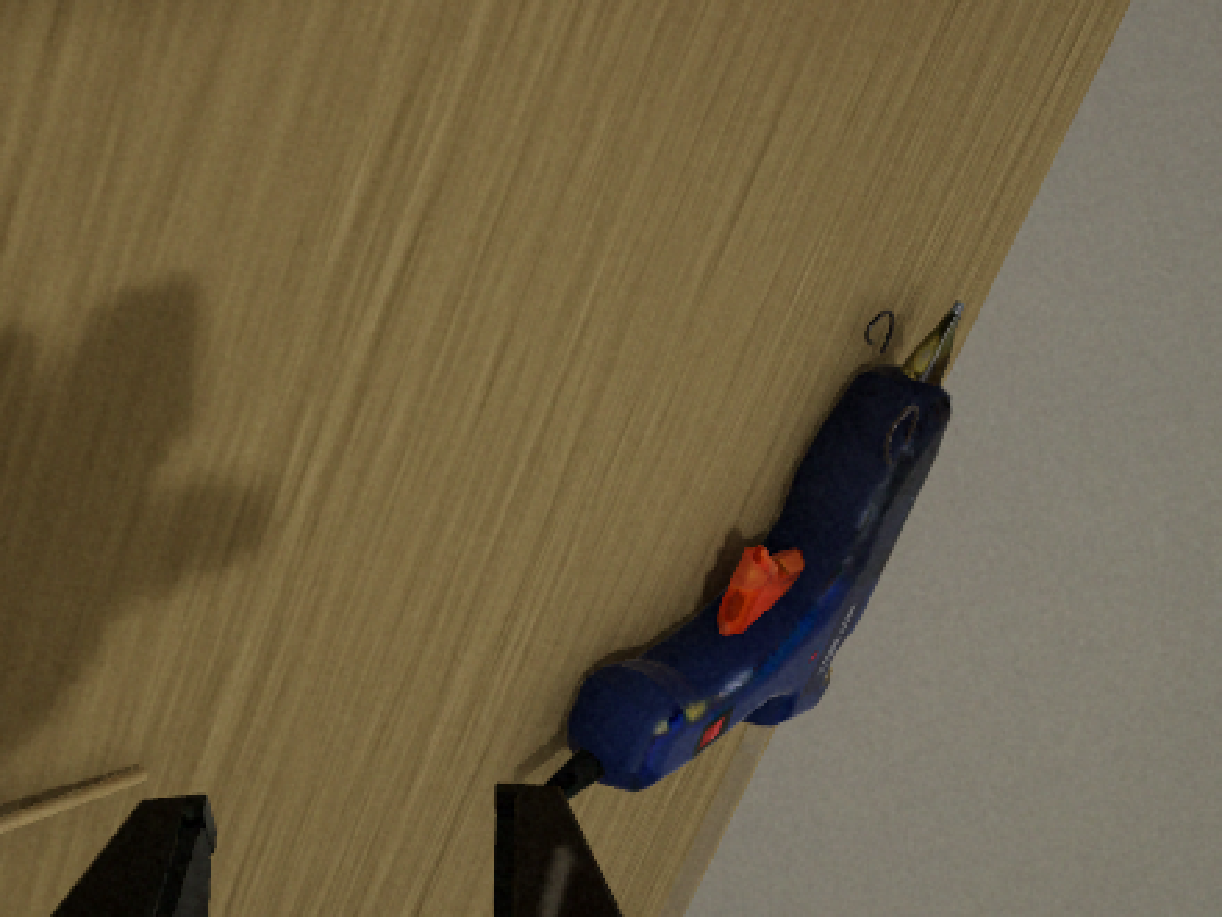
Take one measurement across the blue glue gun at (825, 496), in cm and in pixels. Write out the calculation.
Real span ≈ 15.8 cm
Opposite edges: (637, 791), (936, 325)
Span in the image = sqrt((936 - 637)^2 + (791 - 325)^2) = 554 px
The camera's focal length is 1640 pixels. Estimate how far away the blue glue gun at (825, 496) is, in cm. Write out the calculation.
Distance = focal length * real span / span in the image = 1640 * 15.8 / 554 = 46.8 cm
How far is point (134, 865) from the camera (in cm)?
11.1
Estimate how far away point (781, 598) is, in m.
0.474
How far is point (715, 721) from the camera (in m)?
0.445
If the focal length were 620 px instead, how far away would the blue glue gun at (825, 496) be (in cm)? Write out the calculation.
Distance = focal length * real span / span in the image = 620 * 15.8 / 554 = 17.7 cm
